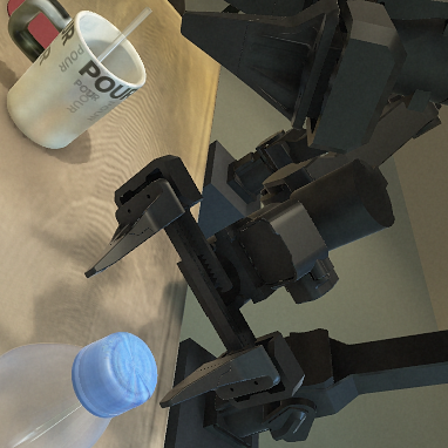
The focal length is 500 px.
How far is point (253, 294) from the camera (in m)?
0.357
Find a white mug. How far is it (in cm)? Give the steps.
Position in the image: (61, 85)
Opposite edges: (7, 103), (110, 22)
Size in the image = √((110 - 7)² + (103 - 22)²) = 131 px
Real size ≈ 14.0 cm
Depth = focal length · real size / size in the image = 500 · 14.0 / 131 = 53.4 cm
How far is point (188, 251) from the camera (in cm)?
35.7
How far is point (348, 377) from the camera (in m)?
0.485
